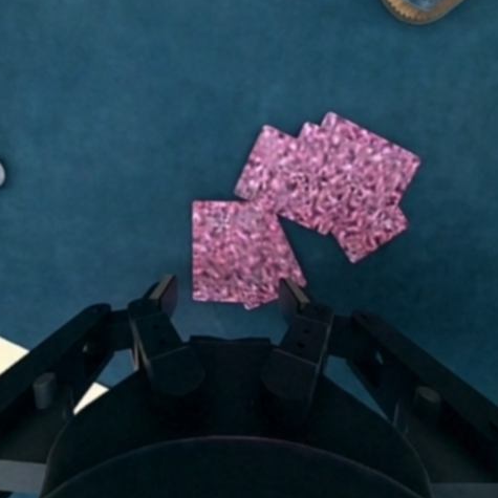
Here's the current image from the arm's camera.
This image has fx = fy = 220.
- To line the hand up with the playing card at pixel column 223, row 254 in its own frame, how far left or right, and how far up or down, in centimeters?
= left: 0.3 / up: 1.4
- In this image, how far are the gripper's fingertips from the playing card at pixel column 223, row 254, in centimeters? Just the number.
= 4.0
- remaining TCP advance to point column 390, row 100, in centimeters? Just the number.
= 5.3
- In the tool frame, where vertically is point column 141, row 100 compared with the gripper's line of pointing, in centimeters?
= up: 13.8
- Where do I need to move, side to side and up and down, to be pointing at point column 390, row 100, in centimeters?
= right: 13.0 / up: 13.9
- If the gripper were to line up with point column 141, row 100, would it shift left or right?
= left
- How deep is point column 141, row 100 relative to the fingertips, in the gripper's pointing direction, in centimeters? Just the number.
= 4.3
